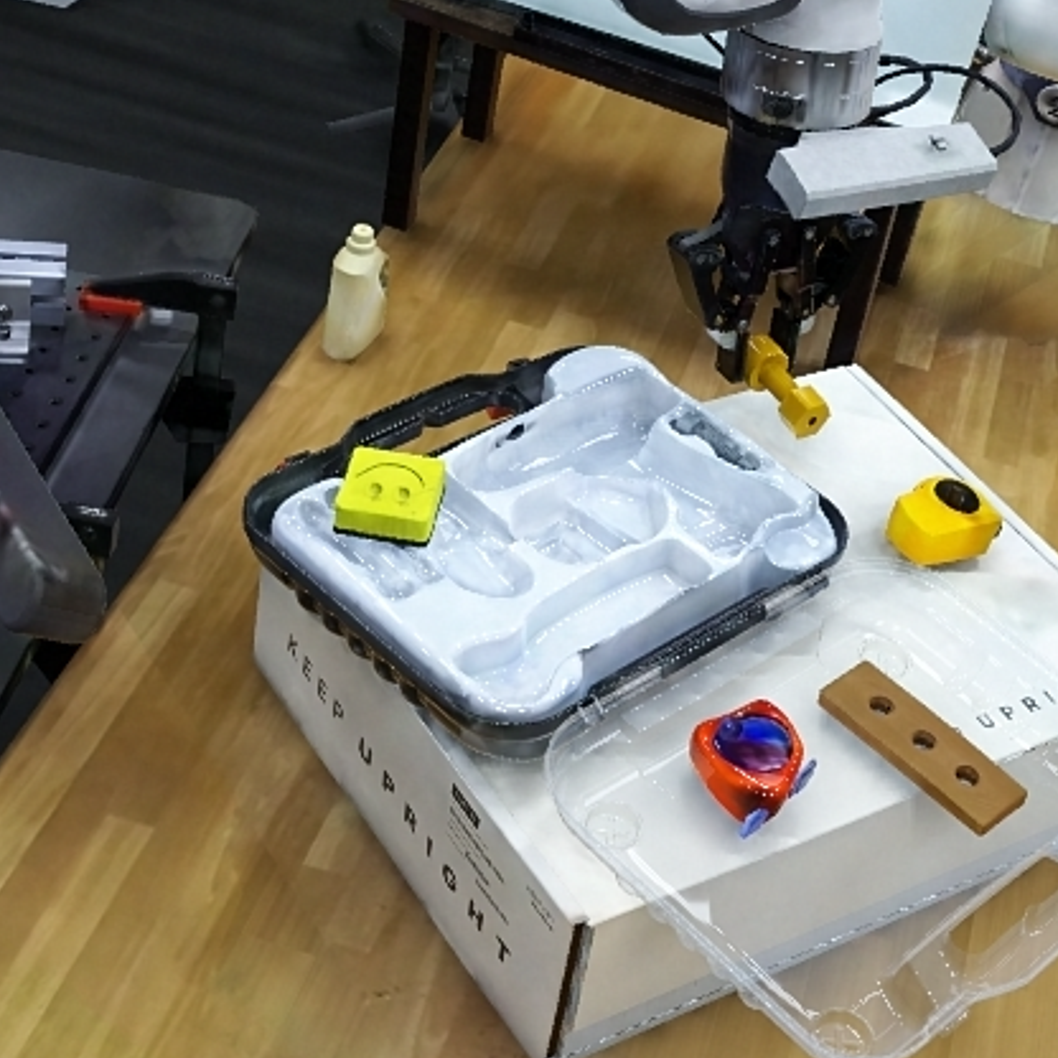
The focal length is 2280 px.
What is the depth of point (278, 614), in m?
1.289
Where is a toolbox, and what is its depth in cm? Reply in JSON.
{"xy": [616, 764], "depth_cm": 115.3}
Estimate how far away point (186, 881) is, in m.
1.197
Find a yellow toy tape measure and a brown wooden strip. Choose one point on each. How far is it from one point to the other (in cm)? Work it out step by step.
Yellow toy tape measure: pixel (944, 509), depth ≈ 134.9 cm
Brown wooden strip: pixel (975, 807), depth ≈ 118.1 cm
Offset across the image ≈ 14.5 cm
Depth offset = 134.9 - 118.1 = 16.8 cm
Distance = sqrt(offset across the image^2 + depth offset^2) = sqrt(14.5^2 + 16.8^2) = 22.2 cm
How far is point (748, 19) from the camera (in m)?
1.221
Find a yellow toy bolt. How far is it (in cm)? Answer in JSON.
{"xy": [761, 377], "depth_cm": 138.8}
